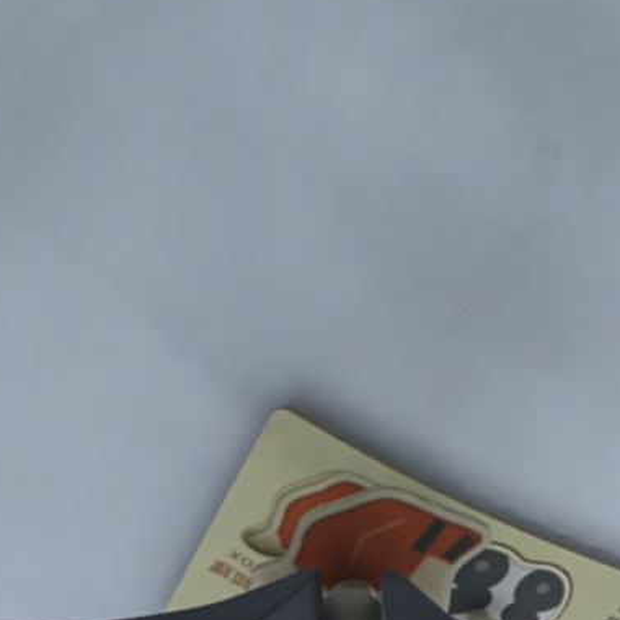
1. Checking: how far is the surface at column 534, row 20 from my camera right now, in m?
About 0.110 metres
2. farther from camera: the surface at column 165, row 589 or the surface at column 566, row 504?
The surface at column 165, row 589
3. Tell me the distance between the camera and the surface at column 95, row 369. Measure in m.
About 0.133 metres
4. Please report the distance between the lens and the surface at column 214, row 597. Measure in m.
About 0.122 metres
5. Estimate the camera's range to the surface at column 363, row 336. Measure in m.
About 0.119 metres
